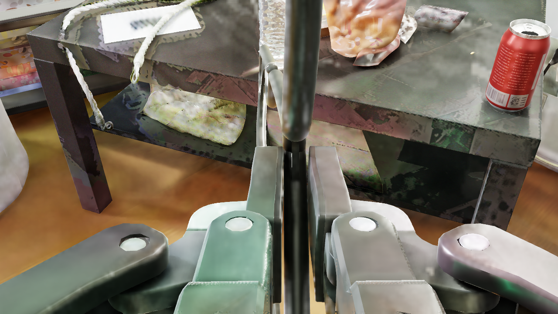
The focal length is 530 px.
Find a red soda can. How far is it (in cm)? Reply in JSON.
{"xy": [519, 70], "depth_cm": 75.1}
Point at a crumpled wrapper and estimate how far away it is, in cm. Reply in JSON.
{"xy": [447, 18], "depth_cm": 97.6}
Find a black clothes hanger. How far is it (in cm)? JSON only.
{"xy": [296, 122], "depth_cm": 10.2}
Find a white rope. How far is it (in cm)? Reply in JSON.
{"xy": [137, 57], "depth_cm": 90.0}
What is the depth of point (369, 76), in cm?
87.9
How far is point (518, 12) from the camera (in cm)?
108.4
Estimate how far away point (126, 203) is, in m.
1.28
